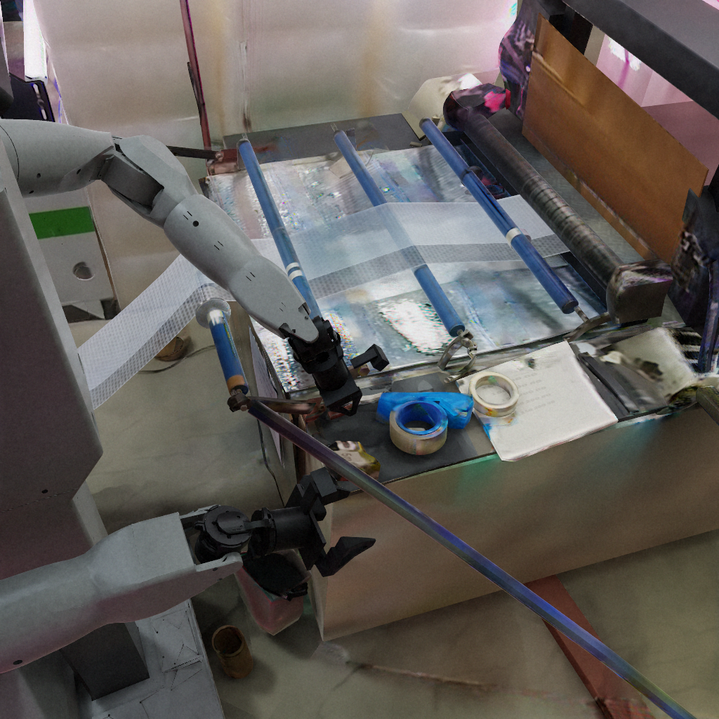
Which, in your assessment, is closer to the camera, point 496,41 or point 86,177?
point 86,177

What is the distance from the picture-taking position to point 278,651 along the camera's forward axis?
181.3cm

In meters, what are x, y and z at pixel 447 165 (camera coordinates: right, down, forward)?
(0.254, -0.560, 2.025)

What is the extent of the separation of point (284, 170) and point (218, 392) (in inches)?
32.64

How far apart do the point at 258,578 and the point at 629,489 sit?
0.888 m

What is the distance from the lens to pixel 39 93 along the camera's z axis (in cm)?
206.3

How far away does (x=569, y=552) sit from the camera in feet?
5.915

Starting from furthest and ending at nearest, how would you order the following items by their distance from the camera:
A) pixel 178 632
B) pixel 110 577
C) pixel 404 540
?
pixel 178 632
pixel 404 540
pixel 110 577

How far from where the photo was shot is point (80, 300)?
2570 mm

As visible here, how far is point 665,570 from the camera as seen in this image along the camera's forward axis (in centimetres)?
201.1

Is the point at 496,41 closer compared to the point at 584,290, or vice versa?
the point at 584,290

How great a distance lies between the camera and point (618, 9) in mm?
1549

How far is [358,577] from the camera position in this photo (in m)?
1.513

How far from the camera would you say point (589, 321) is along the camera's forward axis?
1.475 meters

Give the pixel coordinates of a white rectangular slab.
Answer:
(549, 420)

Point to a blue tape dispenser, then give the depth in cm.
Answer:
[457, 413], 132.7 cm

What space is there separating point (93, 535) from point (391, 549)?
618 mm

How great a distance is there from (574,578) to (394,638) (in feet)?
1.780

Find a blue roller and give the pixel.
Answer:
(210, 319)

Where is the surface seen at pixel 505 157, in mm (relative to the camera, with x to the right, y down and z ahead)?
(390, -537, 1869)
